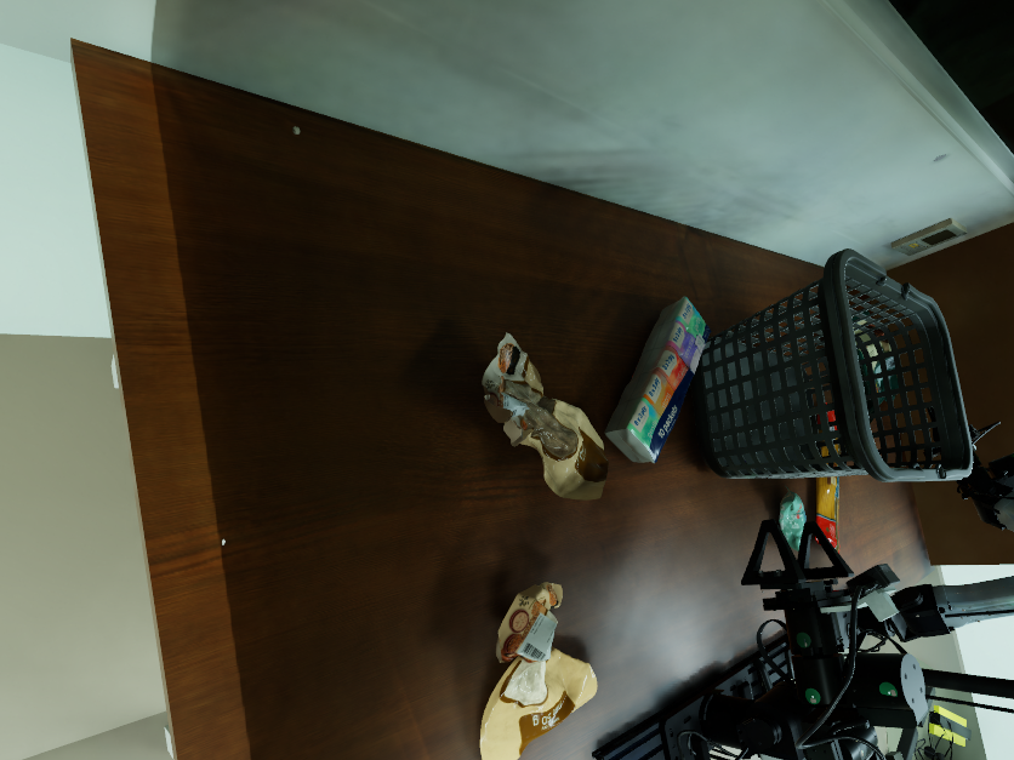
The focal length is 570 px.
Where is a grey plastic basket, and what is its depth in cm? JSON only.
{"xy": [776, 424], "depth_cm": 77.2}
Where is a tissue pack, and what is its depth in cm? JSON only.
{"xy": [684, 326], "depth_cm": 84.2}
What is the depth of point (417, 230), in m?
0.638
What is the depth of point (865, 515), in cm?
128.9
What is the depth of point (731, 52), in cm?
60.6
